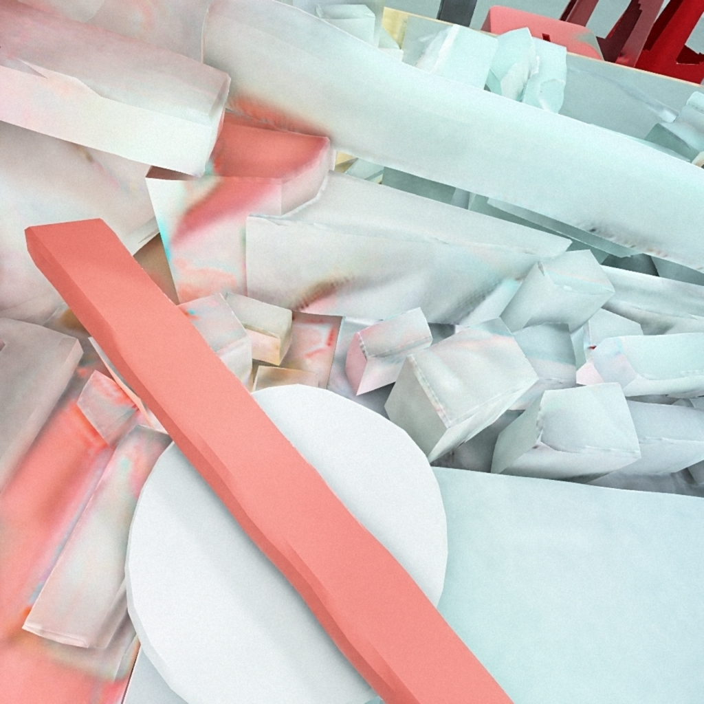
### Seen from the camera, which is farther off, the spot at (567, 114) or the spot at (468, 409)?
The spot at (567, 114) is deeper.

### How far from the camera would you say the spot at (451, 146) is? Answer in centimeters.
Maybe 15.2cm.

### When you look at this photo, can you tell me which of the two, the spot at (550, 533) or the thin salmon-red strip seen at (357, 568), is positioned farther away from the camera that took it?
the spot at (550, 533)

### How much distance separates the camera from the spot at (157, 90)? Answer in centimeters.
Depth: 11.5cm.

### what is distance of the spot at (7, 649) to the camera
Answer in centimeters.
Maybe 10.9cm.

### Tell me the distance between the camera and the spot at (161, 84). Answer in centimeters.
About 11.6cm from the camera.

### What's the spatial distance between the thin salmon-red strip seen at (357, 568) and the spot at (567, 114)? Answer in centimeters.
It comes to 36.6cm.

